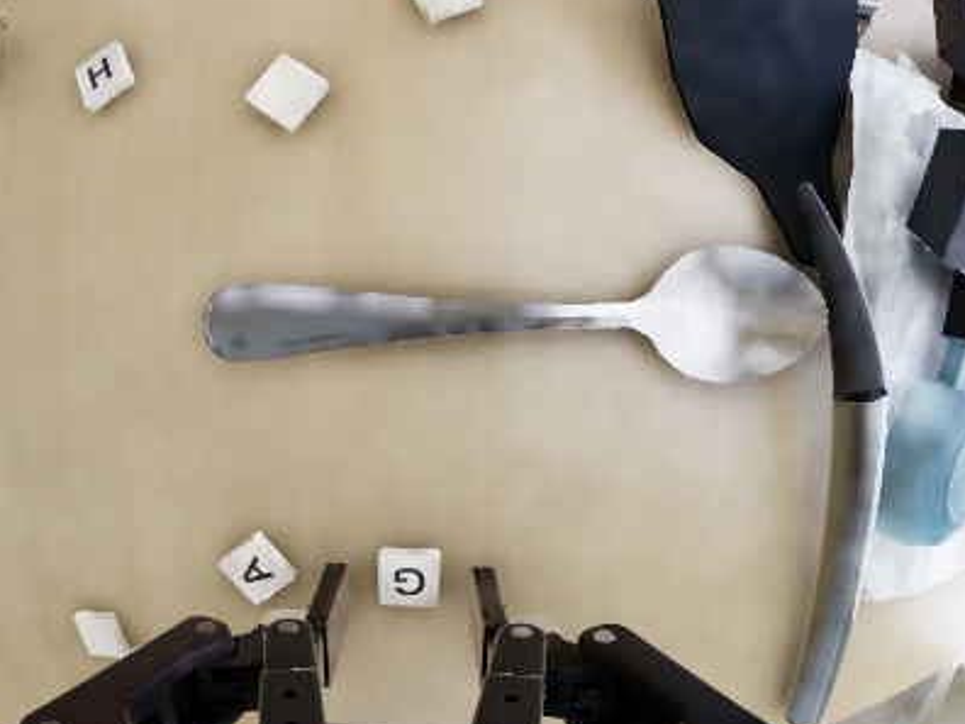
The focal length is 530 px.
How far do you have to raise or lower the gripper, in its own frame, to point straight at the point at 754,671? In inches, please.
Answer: Down by 2.3 in.
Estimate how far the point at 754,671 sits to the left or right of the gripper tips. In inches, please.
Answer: Right by 5.7 in.
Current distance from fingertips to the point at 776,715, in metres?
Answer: 0.195 m.
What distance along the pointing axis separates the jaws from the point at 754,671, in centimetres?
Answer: 0.7 cm.
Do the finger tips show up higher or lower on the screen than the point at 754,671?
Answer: Higher.
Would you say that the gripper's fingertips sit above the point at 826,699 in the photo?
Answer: Yes.
